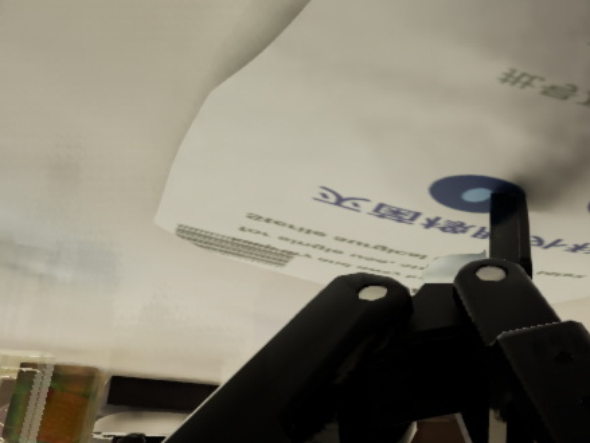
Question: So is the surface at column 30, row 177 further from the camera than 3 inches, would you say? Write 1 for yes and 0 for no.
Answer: 1

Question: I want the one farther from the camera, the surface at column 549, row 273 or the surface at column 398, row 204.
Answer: the surface at column 549, row 273

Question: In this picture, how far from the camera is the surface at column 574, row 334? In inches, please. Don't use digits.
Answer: four inches

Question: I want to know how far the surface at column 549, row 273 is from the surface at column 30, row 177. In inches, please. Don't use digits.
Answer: five inches

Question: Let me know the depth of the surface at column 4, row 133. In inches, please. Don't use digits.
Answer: seven inches

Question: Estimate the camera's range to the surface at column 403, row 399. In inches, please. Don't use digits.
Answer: five inches

